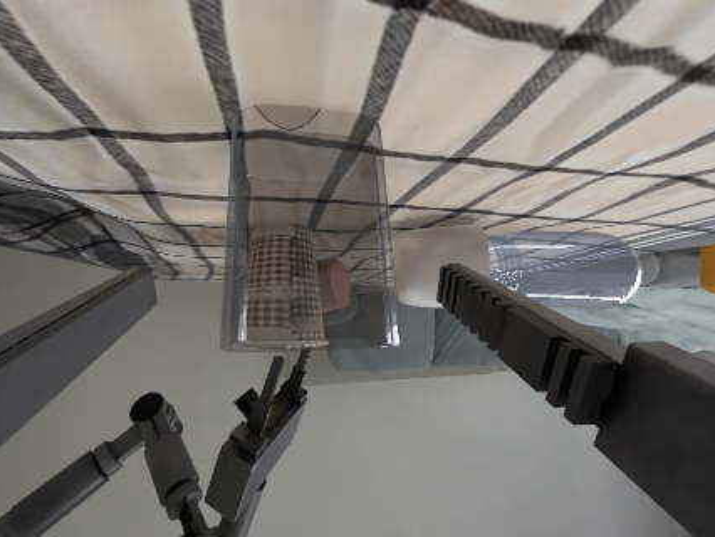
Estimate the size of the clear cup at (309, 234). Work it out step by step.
Actual size ≈ 8.2 cm
Endpoints: (309, 107), (309, 350)
Size in pixels = 350 - 107 = 243 px
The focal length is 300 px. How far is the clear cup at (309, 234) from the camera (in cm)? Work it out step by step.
Distance from the camera = focal length · actual size / size in pixels = 300 · 8.2 / 243 = 10.1 cm
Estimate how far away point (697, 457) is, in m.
0.037
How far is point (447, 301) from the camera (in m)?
0.093
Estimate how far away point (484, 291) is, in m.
0.075
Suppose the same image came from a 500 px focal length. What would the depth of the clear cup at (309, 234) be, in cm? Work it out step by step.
Distance from the camera = focal length · actual size / size in pixels = 500 · 8.2 / 243 = 16.9 cm
